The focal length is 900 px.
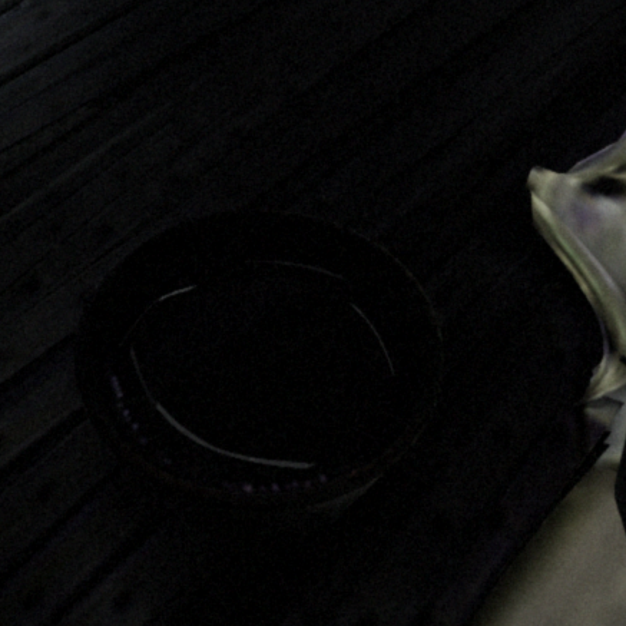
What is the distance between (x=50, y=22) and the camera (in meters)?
0.289

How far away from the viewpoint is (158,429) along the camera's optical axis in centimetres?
15.6

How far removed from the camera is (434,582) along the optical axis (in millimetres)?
168

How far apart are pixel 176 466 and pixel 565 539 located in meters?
0.082

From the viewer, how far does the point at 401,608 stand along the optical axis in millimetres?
165

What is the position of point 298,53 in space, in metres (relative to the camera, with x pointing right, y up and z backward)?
(-0.005, 0.082, -0.280)

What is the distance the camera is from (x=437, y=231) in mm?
238

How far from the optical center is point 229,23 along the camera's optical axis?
0.295 meters

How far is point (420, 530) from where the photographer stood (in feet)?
0.566

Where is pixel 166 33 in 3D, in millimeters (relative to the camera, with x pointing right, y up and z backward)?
(-48, 91, -284)

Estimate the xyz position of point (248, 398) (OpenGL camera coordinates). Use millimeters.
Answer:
(-12, -15, -160)

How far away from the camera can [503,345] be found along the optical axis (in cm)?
20.9

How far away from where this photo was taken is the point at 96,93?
0.261 meters
